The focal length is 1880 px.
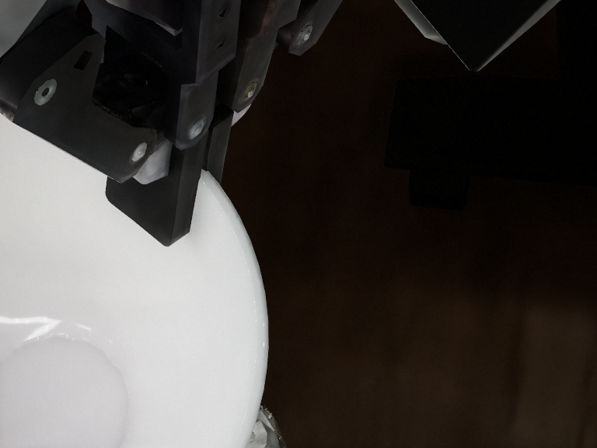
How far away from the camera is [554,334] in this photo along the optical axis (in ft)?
4.910

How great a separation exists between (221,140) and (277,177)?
116.3 centimetres

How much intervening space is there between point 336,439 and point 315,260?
155 mm

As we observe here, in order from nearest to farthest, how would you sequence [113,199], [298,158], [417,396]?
1. [113,199]
2. [417,396]
3. [298,158]

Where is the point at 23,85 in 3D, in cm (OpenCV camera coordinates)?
(-4.9, -2.5, 33.6)

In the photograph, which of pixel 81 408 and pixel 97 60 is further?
pixel 81 408

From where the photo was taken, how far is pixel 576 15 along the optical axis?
126.3cm

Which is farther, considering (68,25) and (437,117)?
(437,117)

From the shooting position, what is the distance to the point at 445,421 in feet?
4.855

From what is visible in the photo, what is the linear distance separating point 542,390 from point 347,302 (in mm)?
174

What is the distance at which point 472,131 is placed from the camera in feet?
4.883

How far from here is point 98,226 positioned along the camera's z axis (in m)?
0.461

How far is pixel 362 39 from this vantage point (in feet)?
5.337

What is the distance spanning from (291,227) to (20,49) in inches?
48.29

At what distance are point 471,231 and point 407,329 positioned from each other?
0.099 m

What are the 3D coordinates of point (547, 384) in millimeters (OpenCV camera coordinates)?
(196, 127, 1481)

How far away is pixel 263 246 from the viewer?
1.560m

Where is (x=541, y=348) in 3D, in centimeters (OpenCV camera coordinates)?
(19.3, 9.9, 149.4)

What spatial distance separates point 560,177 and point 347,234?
0.617 feet

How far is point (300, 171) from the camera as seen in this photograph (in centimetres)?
158.4

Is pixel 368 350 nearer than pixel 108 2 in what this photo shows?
No

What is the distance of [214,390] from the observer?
1.423ft

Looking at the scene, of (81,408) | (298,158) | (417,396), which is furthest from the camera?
(298,158)
